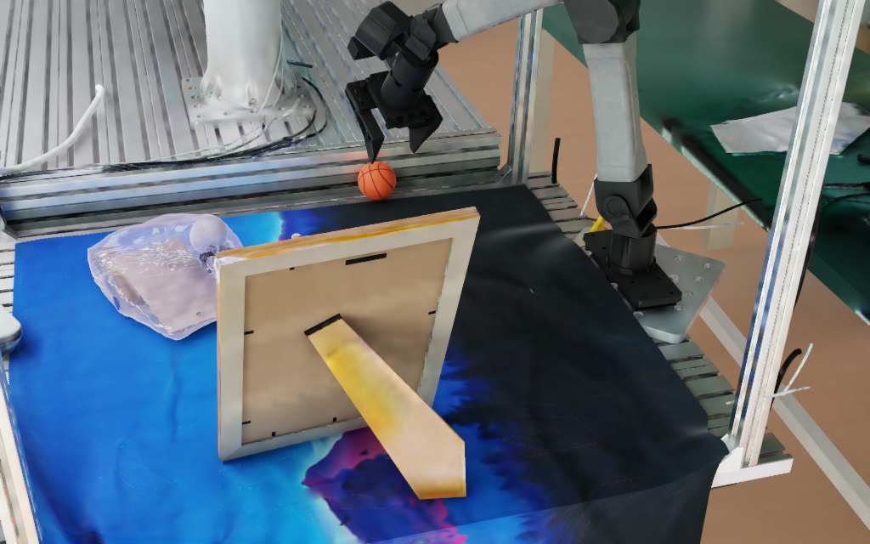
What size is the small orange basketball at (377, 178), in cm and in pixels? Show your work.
Physical size ≈ 6.1 cm
Endpoints: (363, 193), (389, 167)
Size in the image = √((389 − 363)² + (193 − 167)²) = 37 px
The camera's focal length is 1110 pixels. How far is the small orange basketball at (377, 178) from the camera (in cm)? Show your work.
Depth = focal length × physical size / size in the image = 1110 × 6.1 / 37 = 183.0 cm
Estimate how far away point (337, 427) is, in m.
1.307
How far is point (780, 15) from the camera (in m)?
2.713
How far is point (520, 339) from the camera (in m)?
1.497
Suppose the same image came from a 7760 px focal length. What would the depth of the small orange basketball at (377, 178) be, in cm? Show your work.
Depth = focal length × physical size / size in the image = 7760 × 6.1 / 37 = 1279.4 cm
